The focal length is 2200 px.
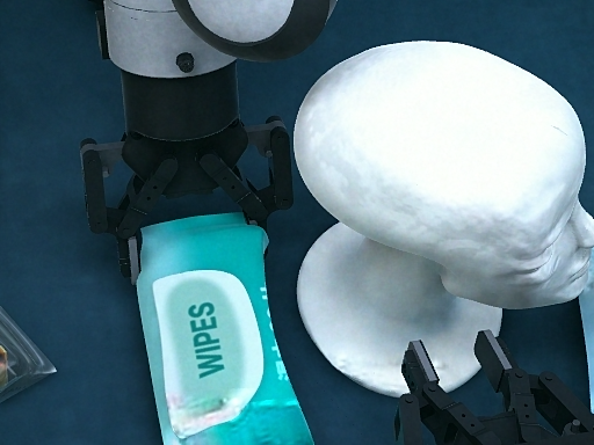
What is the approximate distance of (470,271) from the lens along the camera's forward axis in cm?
134.1

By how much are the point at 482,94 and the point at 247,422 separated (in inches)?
10.84

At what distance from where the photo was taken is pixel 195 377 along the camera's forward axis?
4.689ft

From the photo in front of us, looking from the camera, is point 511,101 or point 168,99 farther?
point 168,99

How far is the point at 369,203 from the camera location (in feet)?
4.319

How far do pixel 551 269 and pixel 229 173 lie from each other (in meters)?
0.230

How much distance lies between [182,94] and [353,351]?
0.225 metres

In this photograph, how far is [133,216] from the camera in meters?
1.460

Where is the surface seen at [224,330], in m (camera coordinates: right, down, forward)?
(-0.047, 0.071, 1.437)

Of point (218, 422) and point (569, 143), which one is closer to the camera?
point (569, 143)

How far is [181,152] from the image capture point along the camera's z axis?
144.4cm

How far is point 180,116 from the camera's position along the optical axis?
1.402m

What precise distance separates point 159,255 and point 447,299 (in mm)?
194

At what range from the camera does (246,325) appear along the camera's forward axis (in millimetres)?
1436

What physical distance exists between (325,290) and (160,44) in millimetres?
236

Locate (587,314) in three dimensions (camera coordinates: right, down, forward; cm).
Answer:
(19.7, 6.3, 149.3)

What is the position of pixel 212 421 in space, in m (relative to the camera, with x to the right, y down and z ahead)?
(-0.054, 0.128, 1.415)

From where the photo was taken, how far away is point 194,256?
1.463 meters

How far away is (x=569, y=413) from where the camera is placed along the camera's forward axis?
1376mm

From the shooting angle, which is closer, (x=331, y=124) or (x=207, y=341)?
(x=331, y=124)

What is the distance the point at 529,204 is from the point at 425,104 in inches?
3.33
